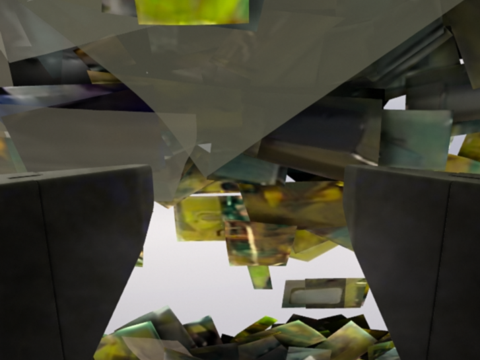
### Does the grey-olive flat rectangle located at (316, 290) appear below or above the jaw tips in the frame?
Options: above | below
below

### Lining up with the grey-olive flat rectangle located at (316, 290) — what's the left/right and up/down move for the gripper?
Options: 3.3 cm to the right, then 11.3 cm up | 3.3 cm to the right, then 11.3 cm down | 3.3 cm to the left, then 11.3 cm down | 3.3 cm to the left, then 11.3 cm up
3.3 cm to the right, then 11.3 cm down

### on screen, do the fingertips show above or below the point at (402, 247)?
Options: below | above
above

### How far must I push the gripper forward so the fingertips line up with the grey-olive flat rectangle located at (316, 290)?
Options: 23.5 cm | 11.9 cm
11.9 cm

